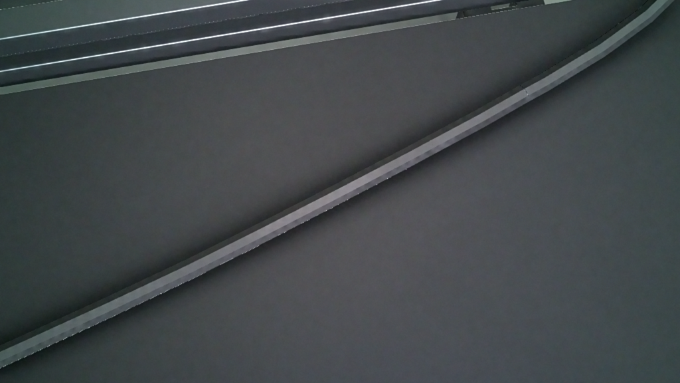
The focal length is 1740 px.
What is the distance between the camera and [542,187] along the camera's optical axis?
21.41 inches

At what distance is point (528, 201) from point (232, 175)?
0.304ft

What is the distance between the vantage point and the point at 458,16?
61.8cm

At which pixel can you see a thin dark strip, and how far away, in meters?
(42, 341), 0.500 meters

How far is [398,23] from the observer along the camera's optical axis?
1.436 meters

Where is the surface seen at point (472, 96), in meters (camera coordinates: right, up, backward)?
(0.042, 0.030, -0.555)

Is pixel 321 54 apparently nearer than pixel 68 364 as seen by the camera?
No

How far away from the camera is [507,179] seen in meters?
0.544

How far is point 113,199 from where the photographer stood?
20.77 inches

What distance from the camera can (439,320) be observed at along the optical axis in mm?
521

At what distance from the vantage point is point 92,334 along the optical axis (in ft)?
1.669

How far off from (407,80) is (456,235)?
0.181ft

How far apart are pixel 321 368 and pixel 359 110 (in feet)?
0.285

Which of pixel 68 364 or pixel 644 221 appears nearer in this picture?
pixel 68 364

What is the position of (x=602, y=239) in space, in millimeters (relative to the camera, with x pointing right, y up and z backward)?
(81, -15, -538)

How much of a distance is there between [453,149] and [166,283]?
102mm

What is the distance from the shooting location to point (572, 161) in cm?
54.9

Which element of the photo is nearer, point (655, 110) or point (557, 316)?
point (557, 316)
